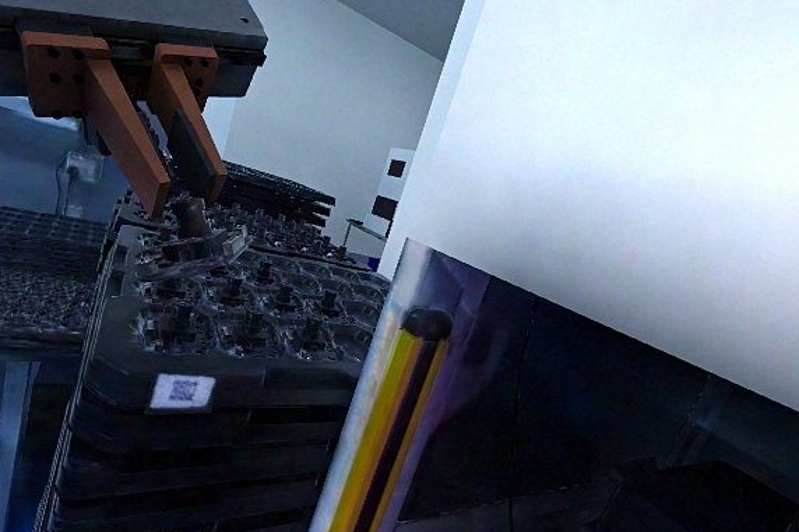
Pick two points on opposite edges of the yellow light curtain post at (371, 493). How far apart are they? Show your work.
Physical size ≈ 3.2 cm
Opposite edges: (343, 484), (389, 500)
Size in the image = √((389 − 343)² + (500 − 484)²) = 49 px
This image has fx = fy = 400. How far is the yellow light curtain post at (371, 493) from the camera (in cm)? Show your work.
Depth = focal length × physical size / size in the image = 400 × 3.2 / 49 = 26.1 cm
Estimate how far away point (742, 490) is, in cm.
29.0
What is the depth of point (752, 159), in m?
0.115
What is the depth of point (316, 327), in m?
0.326
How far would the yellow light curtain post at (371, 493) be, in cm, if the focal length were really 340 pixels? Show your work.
Depth = focal length × physical size / size in the image = 340 × 3.2 / 49 = 22.2 cm
